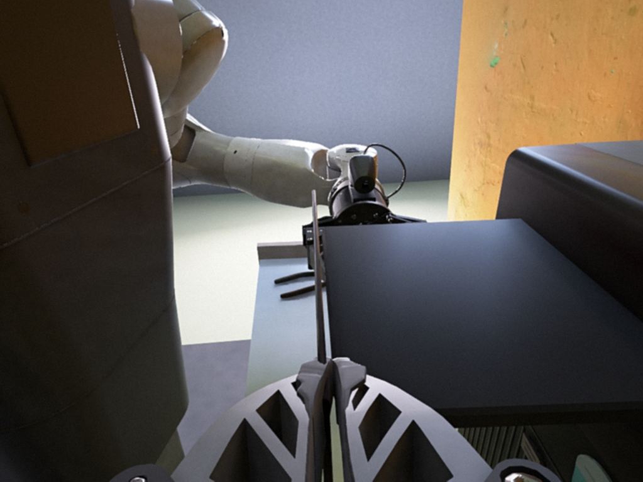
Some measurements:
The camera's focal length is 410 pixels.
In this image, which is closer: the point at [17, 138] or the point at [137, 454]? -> point at [17, 138]
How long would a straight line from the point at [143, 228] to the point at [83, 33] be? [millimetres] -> 121
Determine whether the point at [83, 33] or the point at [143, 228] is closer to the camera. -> point at [83, 33]
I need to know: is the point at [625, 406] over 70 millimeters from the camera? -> Yes
